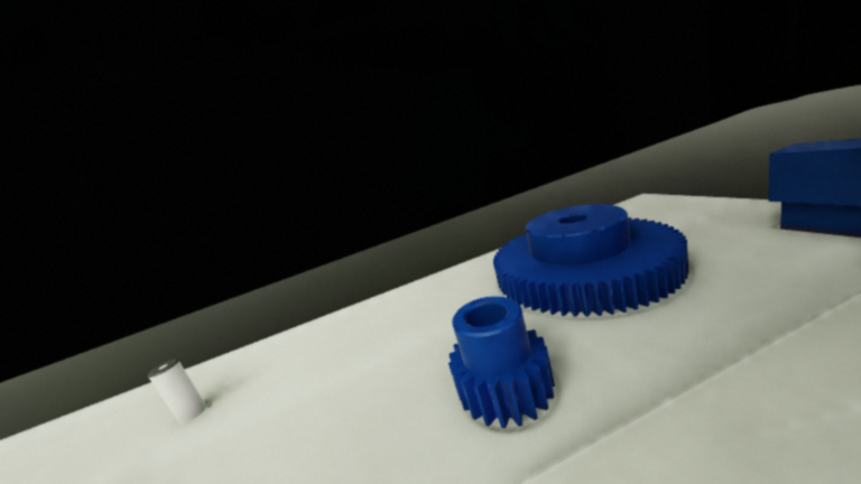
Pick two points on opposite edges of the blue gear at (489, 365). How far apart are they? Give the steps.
Actual size ≈ 2.1 cm
Opposite edges: (452, 377), (547, 347)
Size in pixels = √((547 − 452)² + (377 − 347)²) = 100 px
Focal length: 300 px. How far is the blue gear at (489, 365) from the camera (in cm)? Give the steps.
Distance from the camera = focal length × actual size ÷ size in pixels = 300 × 2.1 ÷ 100 = 6.3 cm
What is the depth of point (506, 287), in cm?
10.8
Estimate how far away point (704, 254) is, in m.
0.100
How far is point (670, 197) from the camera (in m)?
0.158
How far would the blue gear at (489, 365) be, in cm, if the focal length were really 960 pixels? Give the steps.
Distance from the camera = focal length × actual size ÷ size in pixels = 960 × 2.1 ÷ 100 = 20.2 cm
